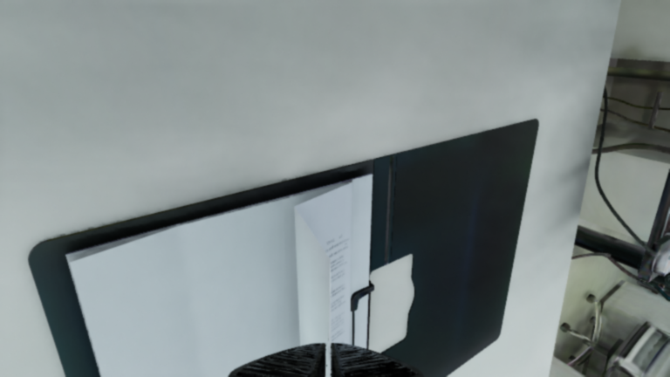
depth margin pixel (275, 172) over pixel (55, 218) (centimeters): 7.3
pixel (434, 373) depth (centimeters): 51.8
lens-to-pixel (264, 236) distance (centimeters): 28.5
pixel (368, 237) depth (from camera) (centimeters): 35.0
